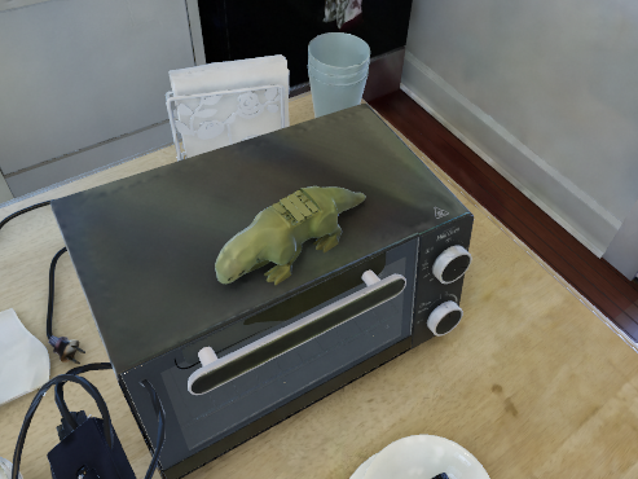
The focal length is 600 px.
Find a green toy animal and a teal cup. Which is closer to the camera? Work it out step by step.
Green toy animal: at (240, 254), depth ≈ 48.9 cm
Teal cup: at (335, 53), depth ≈ 91.5 cm
Comparison: 48.9 < 91.5
Closer: green toy animal
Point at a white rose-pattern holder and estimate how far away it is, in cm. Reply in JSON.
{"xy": [212, 130], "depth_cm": 81.2}
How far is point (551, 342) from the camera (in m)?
0.760
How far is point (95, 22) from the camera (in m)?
1.611
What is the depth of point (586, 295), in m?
1.963
